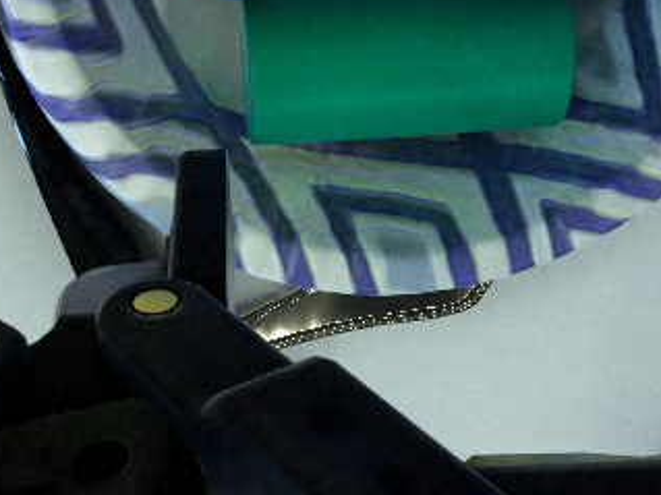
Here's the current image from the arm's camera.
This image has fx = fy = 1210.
Say which is more distant from the camera: the surface at (465, 363) or the green cylinder at (463, 25). -> When the surface at (465, 363) and the green cylinder at (463, 25) are compared by camera distance, the farther is the surface at (465, 363).
How far does the surface at (183, 172) lie from the point of view of this shot? Measure in centimetres. Roughly is fine. -> The estimated depth of the surface at (183, 172) from the camera is 15 cm.
Is the surface at (326, 371) or is the surface at (23, 131) the farther one from the camera? -> For the surface at (326, 371) versus the surface at (23, 131), the deeper object is the surface at (23, 131).
Looking at this photo, would you say the surface at (606, 334) is nearer to the camera than the surface at (502, 102)? True or false? -> false
